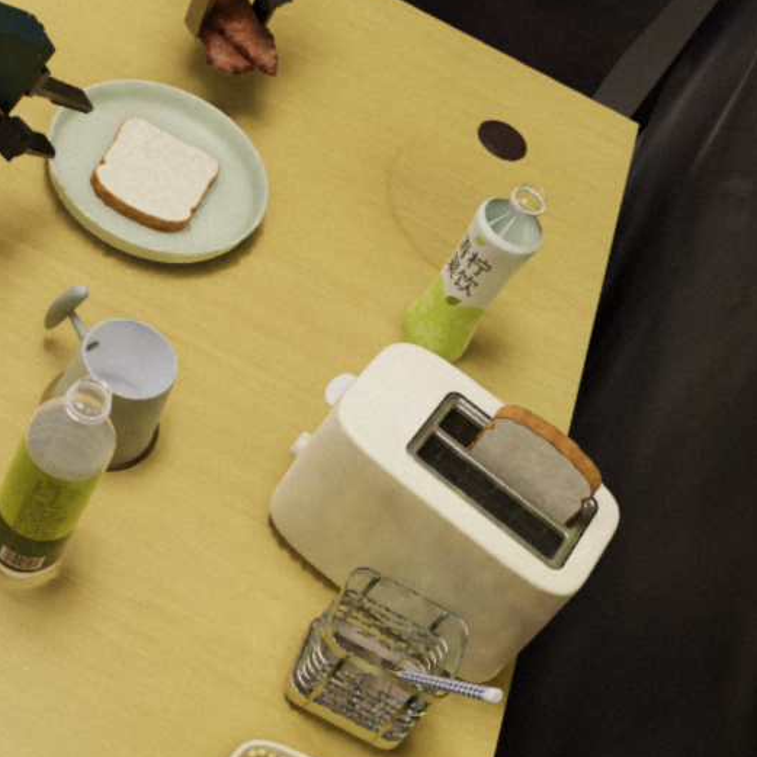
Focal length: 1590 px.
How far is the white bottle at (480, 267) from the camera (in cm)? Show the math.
Real span ≈ 5.5 cm
Edge pixels: (455, 250), (505, 285)
Apparent span = sqrt((505 - 455)^2 + (285 - 250)^2) = 61 px
Distance from the camera = focal length * real span / apparent span = 1590 * 5.5 / 61 = 143.4 cm
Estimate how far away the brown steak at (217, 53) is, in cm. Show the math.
Real span ≈ 5.7 cm
Edge pixels: (199, 36), (240, 75)
Apparent span = sqrt((240 - 199)^2 + (75 - 36)^2) = 57 px
Distance from the camera = focal length * real span / apparent span = 1590 * 5.7 / 57 = 159.0 cm
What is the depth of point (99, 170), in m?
1.450
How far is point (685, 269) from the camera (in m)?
1.739
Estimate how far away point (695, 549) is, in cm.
138.7
